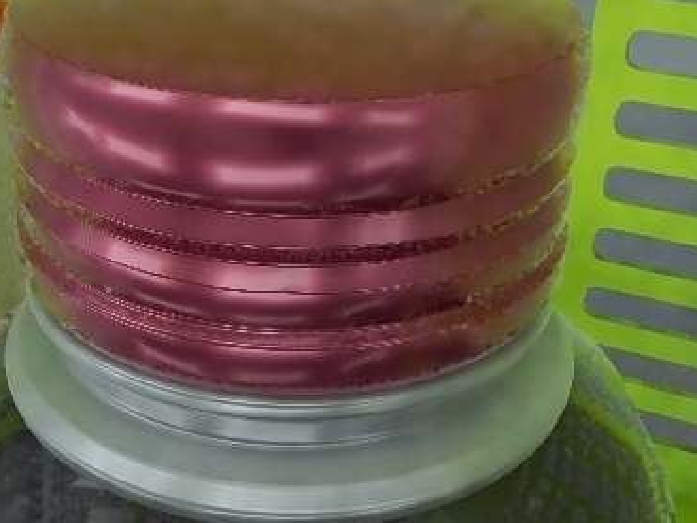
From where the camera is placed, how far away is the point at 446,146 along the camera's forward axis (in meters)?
0.058

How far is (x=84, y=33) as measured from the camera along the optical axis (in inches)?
2.42

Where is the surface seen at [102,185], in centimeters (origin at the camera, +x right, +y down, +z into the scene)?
(-1.4, -0.4, 6.1)

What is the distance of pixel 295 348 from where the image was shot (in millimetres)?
62

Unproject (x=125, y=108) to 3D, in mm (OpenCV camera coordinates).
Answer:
(-12, -8, 57)

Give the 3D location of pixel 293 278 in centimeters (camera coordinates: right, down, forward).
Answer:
(-0.3, 0.1, 6.0)

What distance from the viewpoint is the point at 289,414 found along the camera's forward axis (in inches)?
2.52

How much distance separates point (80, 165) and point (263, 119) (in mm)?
12

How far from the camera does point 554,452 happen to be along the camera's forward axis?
0.245 feet

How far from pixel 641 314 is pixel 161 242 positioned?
0.576 metres

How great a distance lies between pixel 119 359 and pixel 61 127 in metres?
0.015

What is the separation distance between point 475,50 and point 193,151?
0.017 m

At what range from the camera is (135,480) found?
0.219 ft

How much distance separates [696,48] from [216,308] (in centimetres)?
52.5

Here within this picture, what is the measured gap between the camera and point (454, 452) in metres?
0.069

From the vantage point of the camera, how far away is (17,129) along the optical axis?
0.226ft

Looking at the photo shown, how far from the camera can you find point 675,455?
0.807ft
